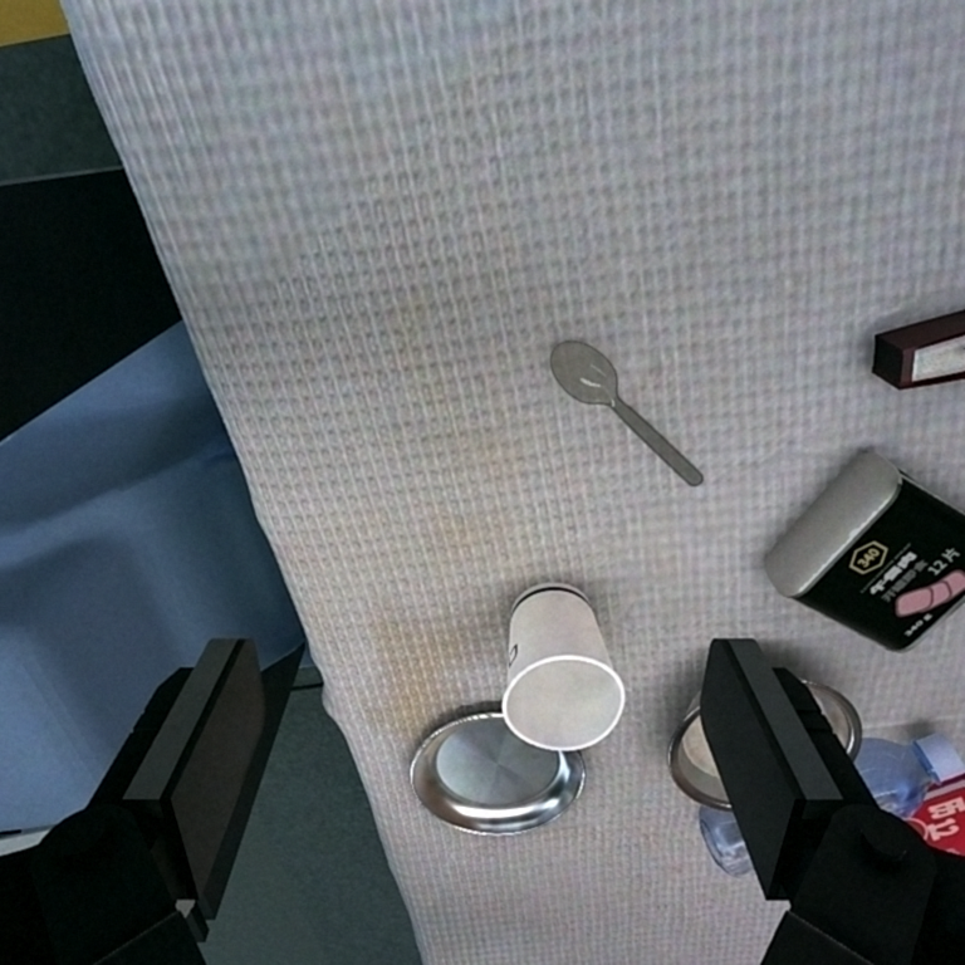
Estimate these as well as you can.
I need to center on the dark red bar near (939, 358). Shift left or right?
Answer:
right
Looking down the gripper's axis, how far ahead of the tips is the spot at (657, 685)? (Unit: centimeters) A rough figure will do.
Answer:
29 centimeters
How big is the sideways gap from the hand to the spoon near (591, 368), and which way? (Unit: centimeters) A rough figure will do.
Answer:
right: 6 centimeters
Give the two-axis move, ignoring depth, that centers the gripper on the spot at (949, 318). (Unit: centimeters) A rough figure will do.
Answer:
right: 26 centimeters and up: 0 centimeters
Forward distance along the gripper's pointing direction, fingertips to the white paper cup near (547, 645)? (Unit: centimeters) A rough figure will do.
Answer:
22 centimeters
